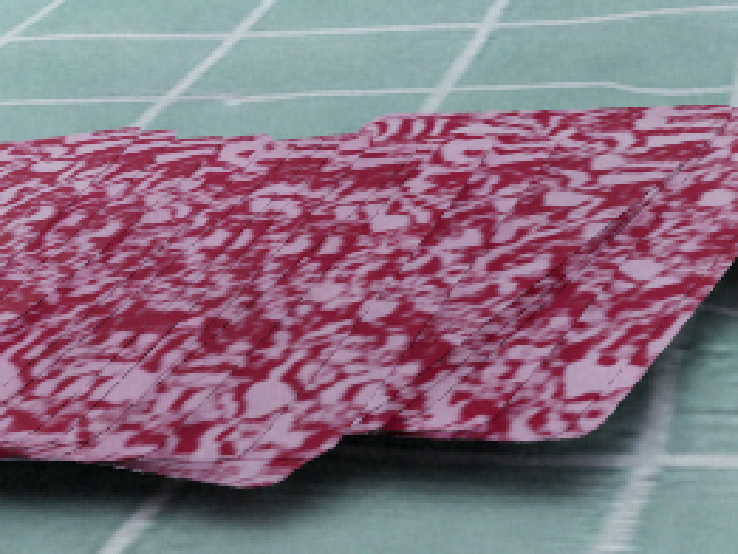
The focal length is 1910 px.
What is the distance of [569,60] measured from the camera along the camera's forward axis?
0.32 meters

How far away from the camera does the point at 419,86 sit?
12.30 inches

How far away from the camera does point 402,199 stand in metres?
0.24

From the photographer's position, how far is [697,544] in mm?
172

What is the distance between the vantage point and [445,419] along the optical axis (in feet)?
0.63

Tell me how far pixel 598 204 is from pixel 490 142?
0.083ft

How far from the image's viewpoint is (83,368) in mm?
210

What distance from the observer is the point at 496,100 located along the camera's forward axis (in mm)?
300

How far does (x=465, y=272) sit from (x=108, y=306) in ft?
0.14

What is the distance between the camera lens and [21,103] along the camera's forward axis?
1.080 feet

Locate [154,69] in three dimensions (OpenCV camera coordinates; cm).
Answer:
(-3.8, -3.7, 34.0)

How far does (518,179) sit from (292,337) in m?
0.05

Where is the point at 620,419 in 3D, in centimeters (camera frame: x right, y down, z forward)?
(2.6, 1.5, 20.2)

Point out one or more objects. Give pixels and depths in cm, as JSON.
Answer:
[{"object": "pink spread cards", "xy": [524, 238], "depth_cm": 23.0}]
